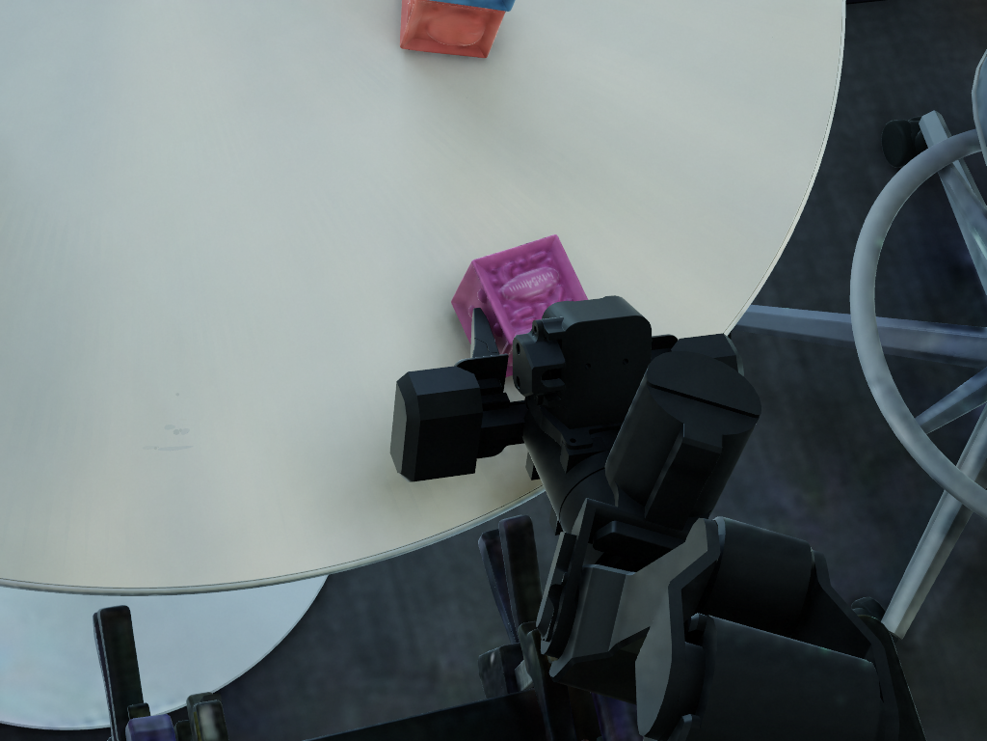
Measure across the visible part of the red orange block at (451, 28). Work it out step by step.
Physical size ≈ 6.1 cm
Edge pixels: (401, 22), (496, 34)
Size in pixels = √((496 − 401)² + (34 − 22)²) = 96 px
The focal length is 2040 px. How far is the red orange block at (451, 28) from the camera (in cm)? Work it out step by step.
Depth = focal length × physical size ÷ size in pixels = 2040 × 6.1 ÷ 96 = 129.6 cm
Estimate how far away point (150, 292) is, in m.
1.138
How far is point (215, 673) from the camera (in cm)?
213.6
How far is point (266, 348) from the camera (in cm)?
114.1
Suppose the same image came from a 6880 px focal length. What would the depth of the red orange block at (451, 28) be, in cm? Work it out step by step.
Depth = focal length × physical size ÷ size in pixels = 6880 × 6.1 ÷ 96 = 437.2 cm
